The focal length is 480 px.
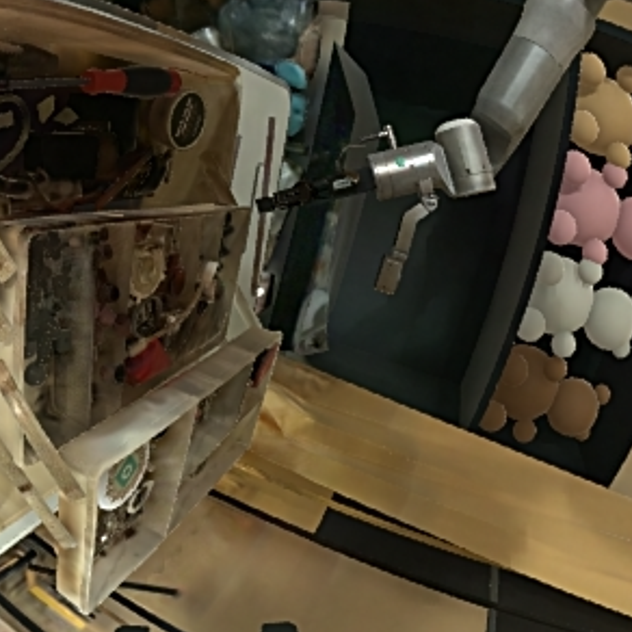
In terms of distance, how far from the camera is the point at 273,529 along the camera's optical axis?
667mm

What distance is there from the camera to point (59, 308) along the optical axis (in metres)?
0.270

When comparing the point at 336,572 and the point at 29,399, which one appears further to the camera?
the point at 336,572

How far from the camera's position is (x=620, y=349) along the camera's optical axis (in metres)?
0.920

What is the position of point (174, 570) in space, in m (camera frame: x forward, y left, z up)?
(0.543, 0.167, -0.332)

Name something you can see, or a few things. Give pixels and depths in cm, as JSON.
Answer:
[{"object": "plush toy", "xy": [563, 295], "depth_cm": 89.5}]

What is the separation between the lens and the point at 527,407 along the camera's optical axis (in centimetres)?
97.5

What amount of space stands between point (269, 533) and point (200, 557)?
11.7 cm

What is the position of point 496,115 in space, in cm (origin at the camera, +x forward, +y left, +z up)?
(50.5, -22.1, 22.4)

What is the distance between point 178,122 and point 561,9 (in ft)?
1.499

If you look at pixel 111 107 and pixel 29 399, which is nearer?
pixel 29 399

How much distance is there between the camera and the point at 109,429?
10.70 inches

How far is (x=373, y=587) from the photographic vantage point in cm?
60.9

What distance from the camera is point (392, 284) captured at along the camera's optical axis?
569 mm

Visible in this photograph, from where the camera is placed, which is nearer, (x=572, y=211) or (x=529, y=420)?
(x=572, y=211)

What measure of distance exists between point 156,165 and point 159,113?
0.053 m

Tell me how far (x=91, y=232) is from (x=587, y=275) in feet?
3.012

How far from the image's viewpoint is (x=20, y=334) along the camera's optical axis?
0.216m
